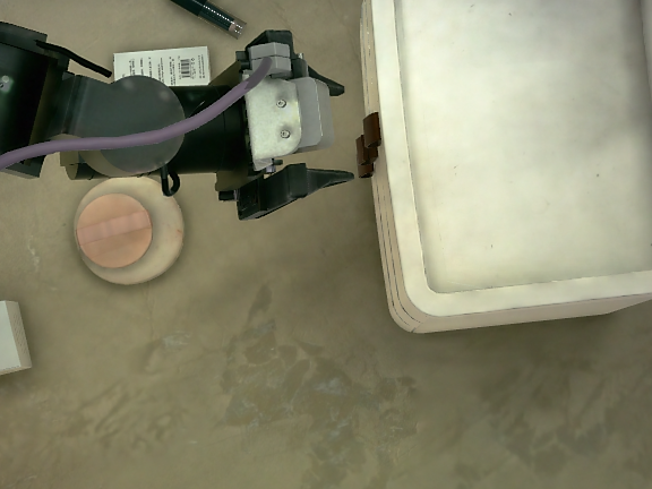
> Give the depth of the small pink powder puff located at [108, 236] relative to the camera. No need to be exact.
Approximately 1.3 meters.
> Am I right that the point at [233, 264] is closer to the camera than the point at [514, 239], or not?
Nope.
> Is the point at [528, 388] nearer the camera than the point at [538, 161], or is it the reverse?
The point at [538, 161].
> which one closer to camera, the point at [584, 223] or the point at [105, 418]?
The point at [584, 223].
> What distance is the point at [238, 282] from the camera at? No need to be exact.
Approximately 1.3 meters.
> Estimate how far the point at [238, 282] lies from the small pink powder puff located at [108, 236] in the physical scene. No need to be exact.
Approximately 0.1 meters.
